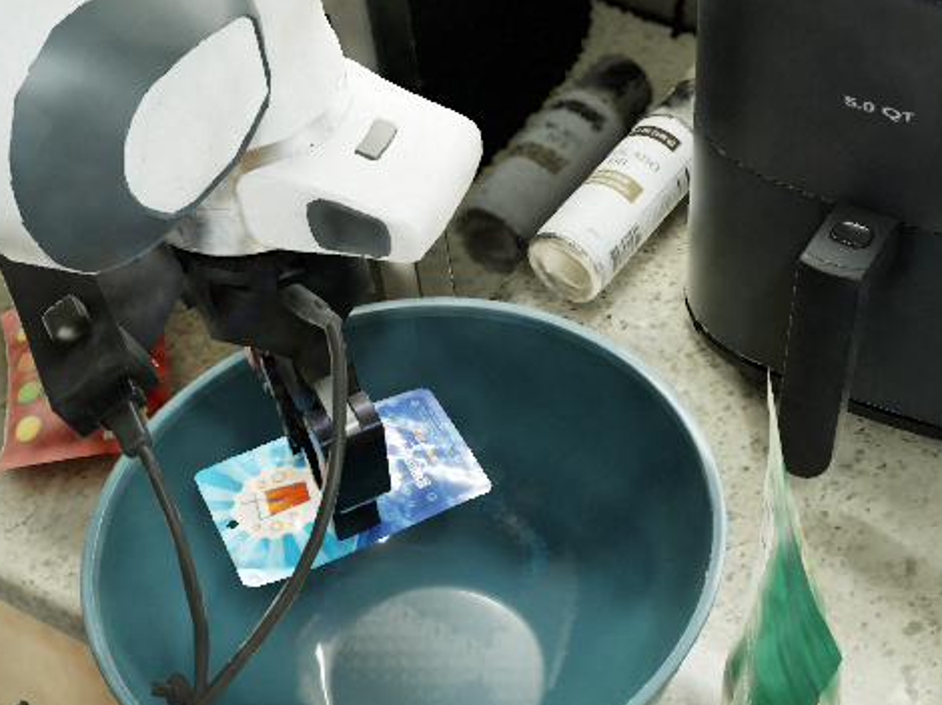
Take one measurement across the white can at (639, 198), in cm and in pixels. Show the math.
Real size ~ 5.2 cm
Endpoints: (599, 164), (663, 219)
Size in the image = sqrt((663 - 599)**2 + (219 - 164)**2) = 84 px
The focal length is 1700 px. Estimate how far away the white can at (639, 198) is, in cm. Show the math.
Distance = focal length * real size / size in the image = 1700 * 5.2 / 84 = 105.2 cm
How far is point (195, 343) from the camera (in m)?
1.044
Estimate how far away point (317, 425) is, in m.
0.673
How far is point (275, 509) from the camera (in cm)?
77.8
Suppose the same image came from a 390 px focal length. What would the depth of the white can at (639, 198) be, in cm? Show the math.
Distance = focal length * real size / size in the image = 390 * 5.2 / 84 = 24.1 cm
